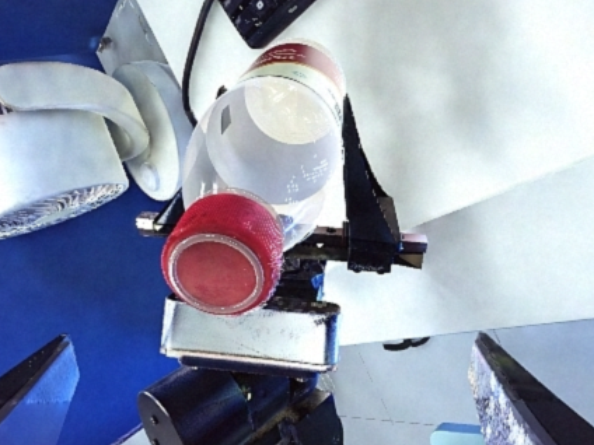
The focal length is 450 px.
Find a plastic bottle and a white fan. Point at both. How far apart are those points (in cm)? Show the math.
Plastic bottle: pixel (301, 95), depth ~ 17.7 cm
White fan: pixel (46, 167), depth ~ 48.9 cm
Difference across the image ~ 28.5 cm
Depth difference = 48.9 - 17.7 = 31.2 cm
Distance = sqrt(difference across the image**2 + depth difference**2) = sqrt(28.5**2 + 31.2**2) = 42.3 cm
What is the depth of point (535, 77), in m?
0.27
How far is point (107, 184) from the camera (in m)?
0.54
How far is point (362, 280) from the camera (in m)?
0.52
